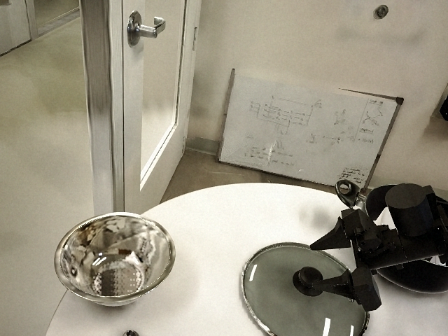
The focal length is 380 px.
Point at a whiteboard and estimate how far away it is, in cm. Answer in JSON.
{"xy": [323, 120], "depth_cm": 210.8}
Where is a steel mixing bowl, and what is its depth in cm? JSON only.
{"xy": [120, 240], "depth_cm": 74.8}
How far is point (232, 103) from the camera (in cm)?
213.8
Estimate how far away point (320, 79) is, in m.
2.005
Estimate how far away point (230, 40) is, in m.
1.965
